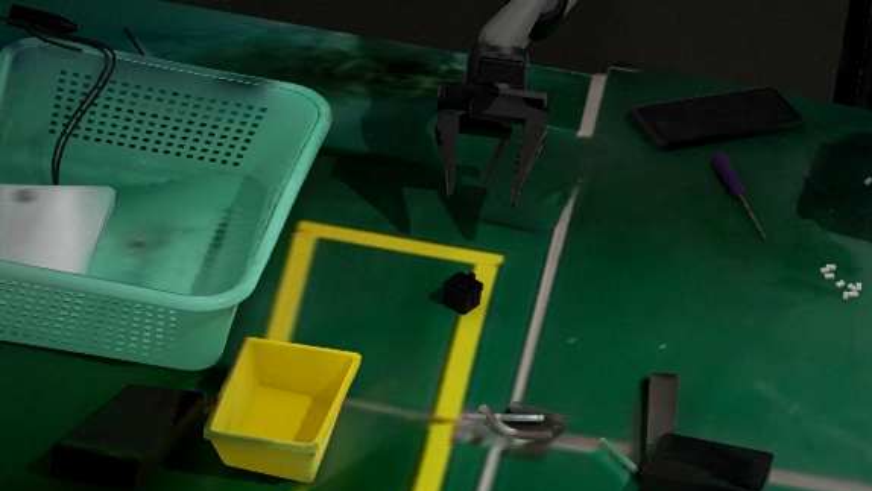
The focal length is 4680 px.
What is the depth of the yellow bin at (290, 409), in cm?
424.7
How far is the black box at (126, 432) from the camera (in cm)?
422.3
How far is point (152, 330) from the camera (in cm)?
411.3
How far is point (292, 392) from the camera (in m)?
4.14
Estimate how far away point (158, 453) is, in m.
4.02
